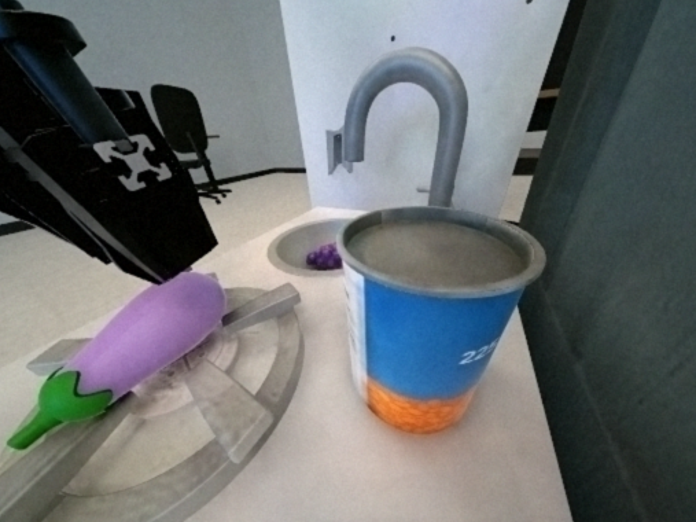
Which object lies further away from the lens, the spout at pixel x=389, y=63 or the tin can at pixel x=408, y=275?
spout
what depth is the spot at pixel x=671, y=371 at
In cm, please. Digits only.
10.0
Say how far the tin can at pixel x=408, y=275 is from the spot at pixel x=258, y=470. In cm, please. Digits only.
9.9
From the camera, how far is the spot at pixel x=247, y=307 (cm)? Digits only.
13.0
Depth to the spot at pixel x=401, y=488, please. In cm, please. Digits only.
7.7
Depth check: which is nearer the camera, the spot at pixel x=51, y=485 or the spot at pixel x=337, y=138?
spot at pixel x=51, y=485
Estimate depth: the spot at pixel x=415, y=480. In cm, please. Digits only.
7.9
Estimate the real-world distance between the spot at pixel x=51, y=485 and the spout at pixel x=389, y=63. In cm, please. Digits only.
26.3
